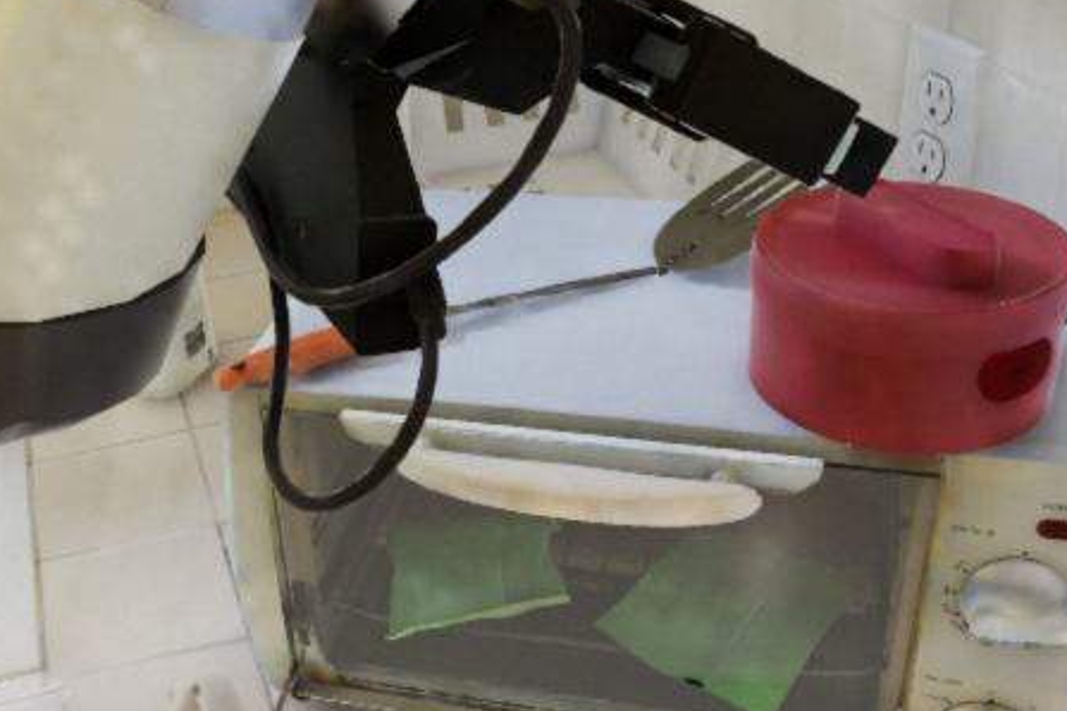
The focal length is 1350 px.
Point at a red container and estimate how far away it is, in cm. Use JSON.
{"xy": [920, 366], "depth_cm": 48.6}
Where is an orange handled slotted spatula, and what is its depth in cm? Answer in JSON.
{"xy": [679, 249], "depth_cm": 65.0}
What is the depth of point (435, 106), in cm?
121.2
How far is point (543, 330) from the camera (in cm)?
60.5
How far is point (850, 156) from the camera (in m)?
0.419
